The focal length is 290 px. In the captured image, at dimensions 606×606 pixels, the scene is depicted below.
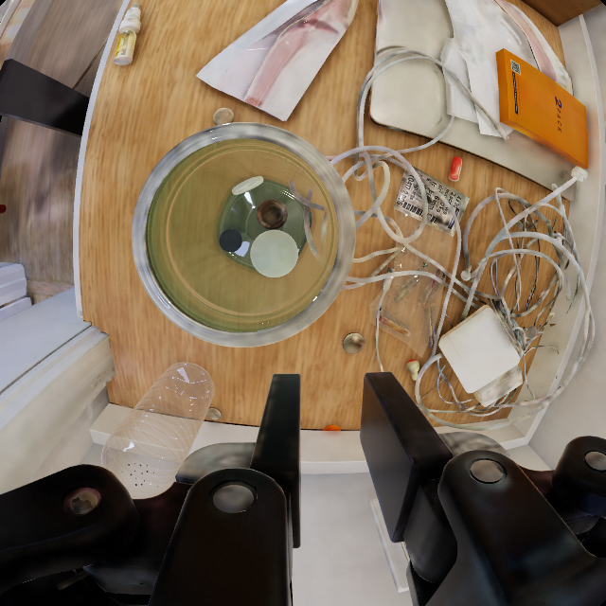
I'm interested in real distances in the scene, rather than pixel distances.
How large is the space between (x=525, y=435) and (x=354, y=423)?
27.0cm

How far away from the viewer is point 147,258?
0.10 metres

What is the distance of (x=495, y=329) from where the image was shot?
254 mm

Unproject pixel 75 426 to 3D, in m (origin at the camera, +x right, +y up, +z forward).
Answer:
(-0.239, -0.130, 0.222)

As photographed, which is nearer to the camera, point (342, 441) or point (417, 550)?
point (417, 550)

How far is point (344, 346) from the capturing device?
0.30 meters

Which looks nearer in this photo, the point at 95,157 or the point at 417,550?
the point at 417,550

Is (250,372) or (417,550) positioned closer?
(417,550)

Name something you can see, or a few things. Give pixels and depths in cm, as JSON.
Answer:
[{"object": "white square adapter", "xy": [484, 337], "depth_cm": 26.0}, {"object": "small clear bag", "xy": [399, 294], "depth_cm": 27.8}, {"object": "white pink cloth", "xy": [275, 44], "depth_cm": 19.4}, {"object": "orange rectangular case", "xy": [542, 112], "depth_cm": 20.1}, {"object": "dark brown disc", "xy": [276, 216], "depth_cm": 24.6}, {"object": "tangled white cables", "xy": [578, 173], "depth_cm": 21.0}]

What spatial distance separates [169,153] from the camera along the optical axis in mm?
89

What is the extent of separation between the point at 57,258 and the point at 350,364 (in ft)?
4.21

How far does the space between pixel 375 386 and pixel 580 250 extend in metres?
0.41

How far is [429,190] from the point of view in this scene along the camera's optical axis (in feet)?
0.84

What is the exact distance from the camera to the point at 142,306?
0.27 meters

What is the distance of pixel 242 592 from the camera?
0.01 meters

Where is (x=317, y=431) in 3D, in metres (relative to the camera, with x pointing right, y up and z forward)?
(0.018, -0.154, 0.327)

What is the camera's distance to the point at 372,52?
21.3 centimetres

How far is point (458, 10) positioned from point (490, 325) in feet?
1.15
